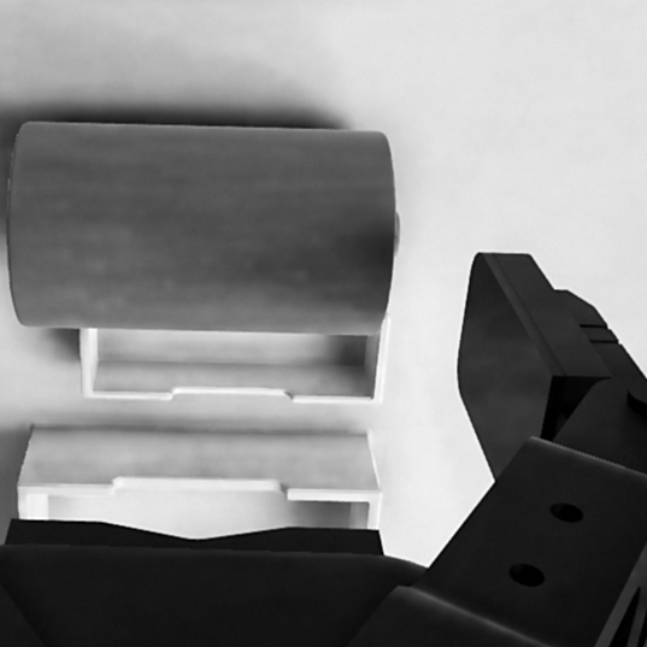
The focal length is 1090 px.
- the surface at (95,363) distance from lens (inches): 7.9
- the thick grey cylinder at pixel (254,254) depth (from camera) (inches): 6.3
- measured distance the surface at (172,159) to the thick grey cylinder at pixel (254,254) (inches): 0.7
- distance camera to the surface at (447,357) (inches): 8.3
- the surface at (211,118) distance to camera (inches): 7.3
